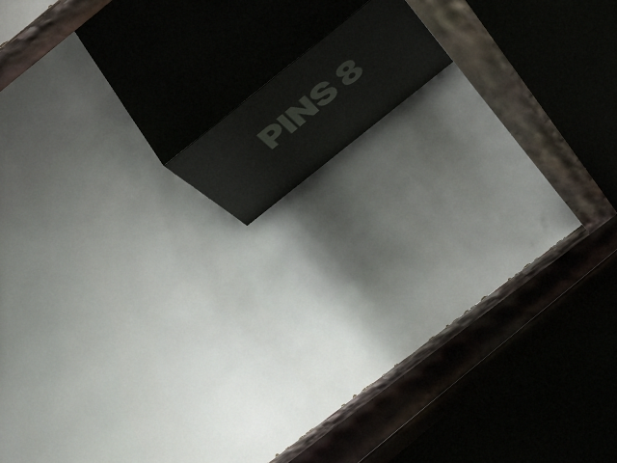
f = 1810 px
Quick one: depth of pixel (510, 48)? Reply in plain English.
From where the picture was taken, pixel (510, 48) is about 69.2 centimeters away.
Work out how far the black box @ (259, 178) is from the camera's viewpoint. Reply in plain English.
From the viewpoint of this photo, the black box @ (259, 178) is 67.2 centimeters away.
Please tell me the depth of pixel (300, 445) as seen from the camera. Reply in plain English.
Pixel (300, 445) is at a depth of 66.8 centimeters.
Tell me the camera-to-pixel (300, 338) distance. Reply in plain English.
Along the camera's viewing axis, pixel (300, 338) is 67.4 centimeters out.
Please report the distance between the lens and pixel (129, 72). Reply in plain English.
The distance from the camera to pixel (129, 72) is 64.5 centimeters.
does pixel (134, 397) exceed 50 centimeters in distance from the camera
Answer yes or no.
Yes.
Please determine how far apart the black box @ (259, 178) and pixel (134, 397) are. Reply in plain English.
Going straight from the black box @ (259, 178) to pixel (134, 397) covers 9.8 centimeters.
